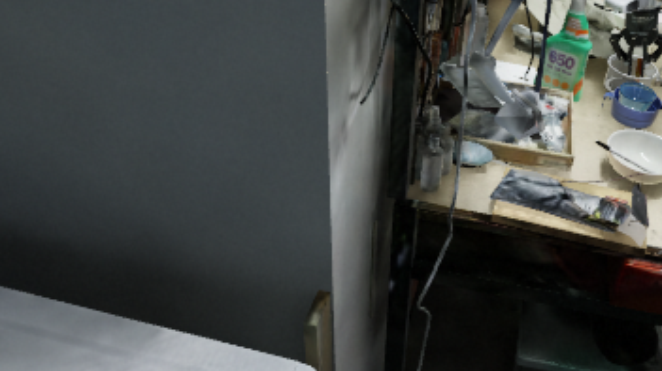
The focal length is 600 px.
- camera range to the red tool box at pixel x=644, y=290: 97.3 cm
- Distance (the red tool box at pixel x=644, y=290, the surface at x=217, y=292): 70.3 cm
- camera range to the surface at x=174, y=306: 100.5 cm
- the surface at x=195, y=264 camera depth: 92.3 cm
